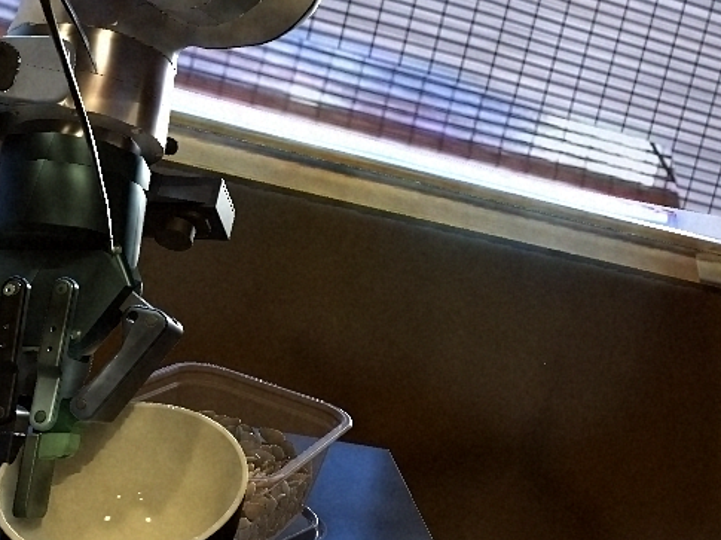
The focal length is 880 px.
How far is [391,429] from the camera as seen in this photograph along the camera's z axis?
1475 millimetres

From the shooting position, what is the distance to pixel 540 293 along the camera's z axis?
4.827 ft

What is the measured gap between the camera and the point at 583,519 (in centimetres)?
156.8

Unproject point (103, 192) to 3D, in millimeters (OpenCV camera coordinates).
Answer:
(-105, -32, 365)

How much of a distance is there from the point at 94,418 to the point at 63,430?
0.02m

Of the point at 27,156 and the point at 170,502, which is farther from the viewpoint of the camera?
the point at 170,502

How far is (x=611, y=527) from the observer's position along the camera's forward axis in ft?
5.19

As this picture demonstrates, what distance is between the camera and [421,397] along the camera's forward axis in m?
1.47

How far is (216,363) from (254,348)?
64 millimetres

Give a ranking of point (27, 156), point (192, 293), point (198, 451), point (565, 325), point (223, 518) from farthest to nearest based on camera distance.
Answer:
point (565, 325)
point (192, 293)
point (198, 451)
point (27, 156)
point (223, 518)

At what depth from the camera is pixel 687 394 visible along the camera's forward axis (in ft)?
5.10

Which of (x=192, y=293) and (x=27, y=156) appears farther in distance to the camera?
(x=192, y=293)

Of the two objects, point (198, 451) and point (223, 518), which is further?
point (198, 451)

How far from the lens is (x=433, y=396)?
4.841 feet

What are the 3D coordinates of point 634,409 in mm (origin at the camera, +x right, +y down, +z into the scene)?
(477, 243, 1543)

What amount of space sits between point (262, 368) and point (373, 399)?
0.624 ft

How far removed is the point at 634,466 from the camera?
5.134ft

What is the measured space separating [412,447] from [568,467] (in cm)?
28.4

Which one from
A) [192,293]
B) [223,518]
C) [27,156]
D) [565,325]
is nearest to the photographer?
[223,518]

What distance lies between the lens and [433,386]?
57.95 inches

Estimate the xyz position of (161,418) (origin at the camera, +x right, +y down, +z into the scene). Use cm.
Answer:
(-10.2, 7.6, 46.4)

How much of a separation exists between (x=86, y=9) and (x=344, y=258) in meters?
0.98

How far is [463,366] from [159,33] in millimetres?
1097
